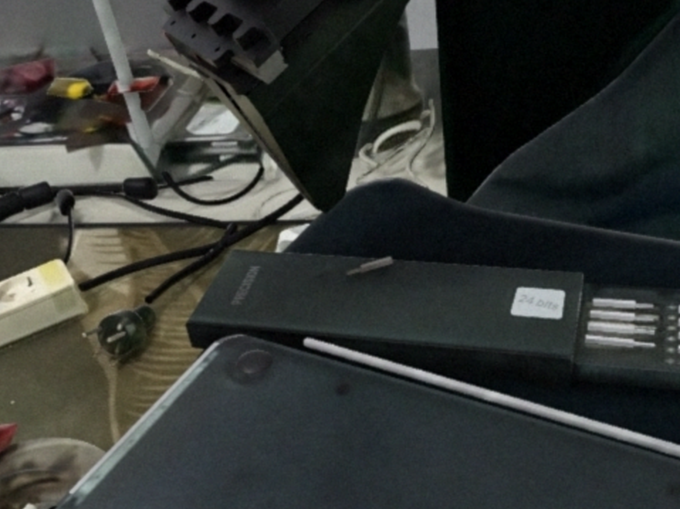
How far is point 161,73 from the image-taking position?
96.5cm

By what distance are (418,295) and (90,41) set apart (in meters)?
0.905

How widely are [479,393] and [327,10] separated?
14.1 centimetres

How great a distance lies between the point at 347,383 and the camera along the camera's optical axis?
1.094ft

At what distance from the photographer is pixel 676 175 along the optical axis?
25.38 inches

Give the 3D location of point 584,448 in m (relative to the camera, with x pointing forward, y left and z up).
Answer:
(0.295, -0.075, -0.061)

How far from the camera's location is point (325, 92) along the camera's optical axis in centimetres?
34.6

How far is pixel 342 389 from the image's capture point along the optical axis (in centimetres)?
33.1

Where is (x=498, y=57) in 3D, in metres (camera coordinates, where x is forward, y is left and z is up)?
(0.706, -0.113, 0.141)

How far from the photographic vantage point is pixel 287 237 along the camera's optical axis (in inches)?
29.68

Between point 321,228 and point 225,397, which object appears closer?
point 225,397

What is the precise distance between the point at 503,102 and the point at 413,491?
19.08 inches

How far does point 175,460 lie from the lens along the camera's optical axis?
31.1 cm

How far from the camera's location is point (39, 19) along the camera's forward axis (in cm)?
117.0

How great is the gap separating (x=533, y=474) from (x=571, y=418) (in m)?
0.029

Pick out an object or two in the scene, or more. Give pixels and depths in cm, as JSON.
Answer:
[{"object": "black power plug", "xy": [128, 332], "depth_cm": 70.2}, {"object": "white power strip", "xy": [13, 319], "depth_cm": 74.3}]

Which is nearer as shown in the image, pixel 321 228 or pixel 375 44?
pixel 375 44
